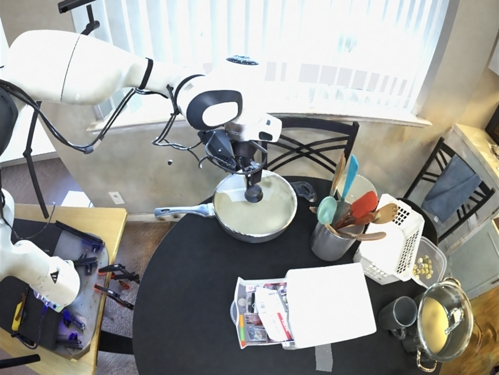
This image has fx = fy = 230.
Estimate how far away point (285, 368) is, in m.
0.47
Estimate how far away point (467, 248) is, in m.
1.02
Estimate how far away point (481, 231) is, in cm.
91.1
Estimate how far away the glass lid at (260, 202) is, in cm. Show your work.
Physical span ~ 27.1 cm
Endpoints: (213, 209), (296, 198)
Apparent span = sqrt((296 - 213)**2 + (209 - 198)**2) = 84 px
Distance = focal length * physical span / apparent span = 230 * 27.1 / 84 = 74.2 cm
